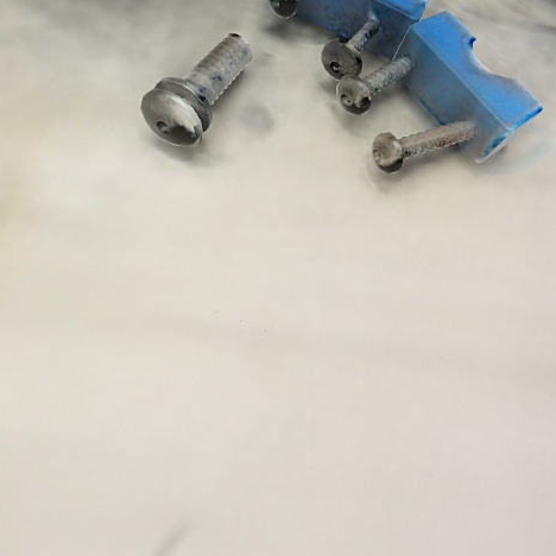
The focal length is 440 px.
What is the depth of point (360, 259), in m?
0.067
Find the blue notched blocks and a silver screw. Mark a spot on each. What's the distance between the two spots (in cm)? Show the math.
Blue notched blocks: pixel (484, 96), depth ≈ 7.4 cm
Silver screw: pixel (164, 109), depth ≈ 6.0 cm
Gap across the image ≈ 4.9 cm
Depth gap = 7.4 - 6.0 = 1.4 cm
Total distance = √(gap across the image² + depth gap²) = √(4.9² + 1.4²) = 5.1 cm
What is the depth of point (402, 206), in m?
0.074
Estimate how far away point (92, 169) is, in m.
0.063
